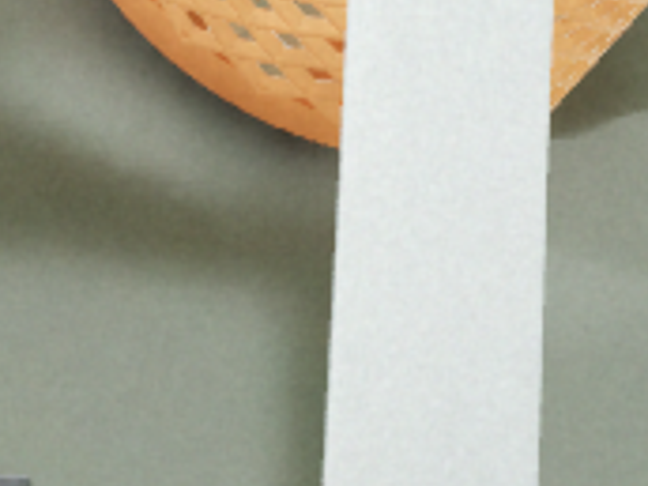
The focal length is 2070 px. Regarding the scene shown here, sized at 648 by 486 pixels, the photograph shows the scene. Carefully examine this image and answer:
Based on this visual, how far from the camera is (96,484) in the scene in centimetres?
23.1

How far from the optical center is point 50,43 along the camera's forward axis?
0.268 meters

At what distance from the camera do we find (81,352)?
24.1cm

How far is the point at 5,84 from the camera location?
10.24 inches

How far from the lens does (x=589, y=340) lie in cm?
27.7

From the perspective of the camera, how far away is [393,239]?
9.8cm

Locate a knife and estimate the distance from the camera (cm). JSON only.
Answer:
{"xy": [438, 103], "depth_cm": 9.7}

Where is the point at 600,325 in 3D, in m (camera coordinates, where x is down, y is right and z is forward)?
(0.011, 0.037, 0.280)

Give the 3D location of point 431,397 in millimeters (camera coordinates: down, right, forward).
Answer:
(7, 5, 101)

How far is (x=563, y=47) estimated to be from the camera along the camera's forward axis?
0.268 meters

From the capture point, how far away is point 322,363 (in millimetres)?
255

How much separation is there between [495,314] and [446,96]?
11 millimetres

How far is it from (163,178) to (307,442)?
0.130 feet
